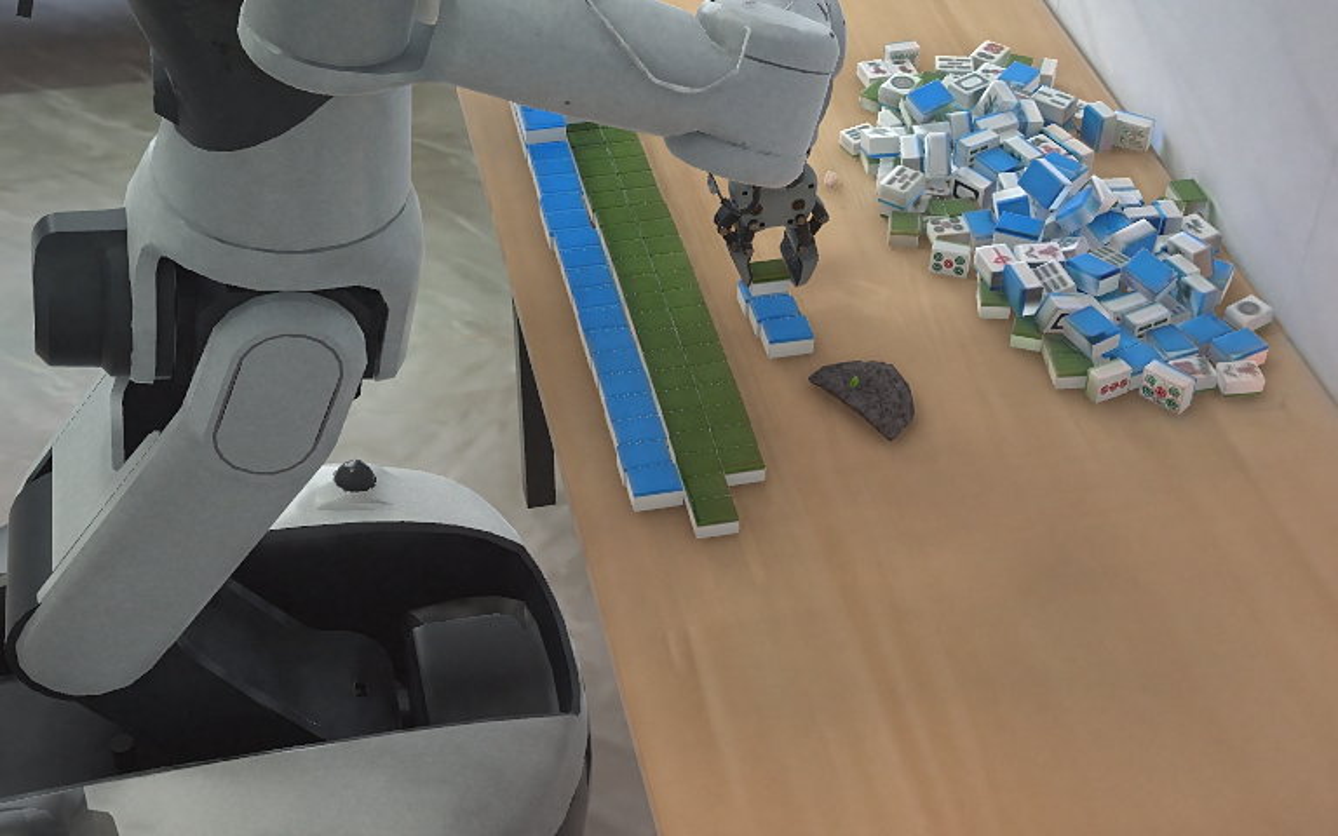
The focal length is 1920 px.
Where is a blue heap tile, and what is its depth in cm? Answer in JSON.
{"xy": [1154, 272], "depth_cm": 179.0}
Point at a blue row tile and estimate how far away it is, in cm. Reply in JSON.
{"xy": [628, 384], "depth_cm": 170.3}
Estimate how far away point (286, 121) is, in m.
1.481
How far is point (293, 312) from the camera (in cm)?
161.4
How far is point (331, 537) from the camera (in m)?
2.116
